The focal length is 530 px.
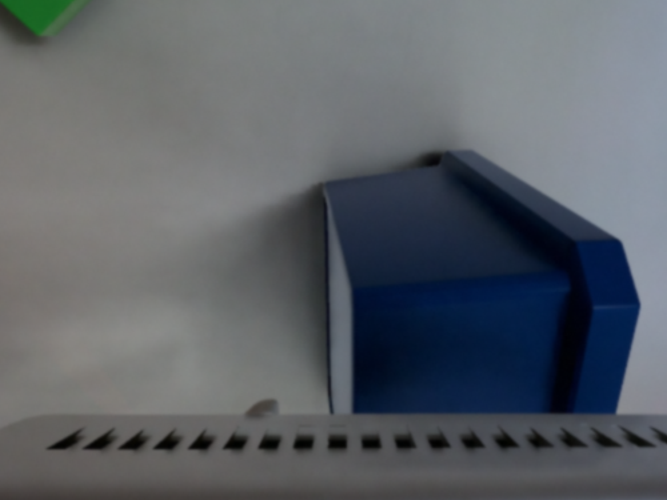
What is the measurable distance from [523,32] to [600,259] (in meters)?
0.12

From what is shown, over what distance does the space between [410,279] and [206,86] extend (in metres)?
0.10

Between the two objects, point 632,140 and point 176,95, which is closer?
point 176,95

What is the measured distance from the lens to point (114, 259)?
181 mm

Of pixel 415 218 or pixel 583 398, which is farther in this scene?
pixel 415 218

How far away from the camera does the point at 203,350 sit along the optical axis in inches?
7.98

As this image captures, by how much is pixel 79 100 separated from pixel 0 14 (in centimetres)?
2.8

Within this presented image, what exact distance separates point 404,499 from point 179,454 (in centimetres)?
1.9

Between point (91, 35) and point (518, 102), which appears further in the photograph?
point (518, 102)

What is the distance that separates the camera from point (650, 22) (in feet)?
0.68

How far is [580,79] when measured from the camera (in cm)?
20.9

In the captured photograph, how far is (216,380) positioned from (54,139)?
104 mm

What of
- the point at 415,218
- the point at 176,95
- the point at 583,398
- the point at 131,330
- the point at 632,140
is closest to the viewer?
the point at 583,398

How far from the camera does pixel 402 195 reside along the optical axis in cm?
16.4

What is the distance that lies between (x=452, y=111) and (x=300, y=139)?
0.193 feet

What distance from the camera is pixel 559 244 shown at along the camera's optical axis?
0.11m

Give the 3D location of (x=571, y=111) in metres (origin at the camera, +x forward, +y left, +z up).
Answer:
(0.212, -0.096, 0.056)

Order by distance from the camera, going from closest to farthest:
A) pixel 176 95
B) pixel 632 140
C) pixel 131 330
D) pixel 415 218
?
pixel 415 218, pixel 176 95, pixel 131 330, pixel 632 140

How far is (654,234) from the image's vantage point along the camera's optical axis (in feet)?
0.82

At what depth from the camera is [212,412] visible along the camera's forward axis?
214mm

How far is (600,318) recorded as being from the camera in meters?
0.10

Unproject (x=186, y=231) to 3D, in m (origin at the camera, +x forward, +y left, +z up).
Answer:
(0.185, 0.051, 0.006)

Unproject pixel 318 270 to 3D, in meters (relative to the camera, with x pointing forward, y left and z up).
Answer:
(0.205, 0.006, -0.008)
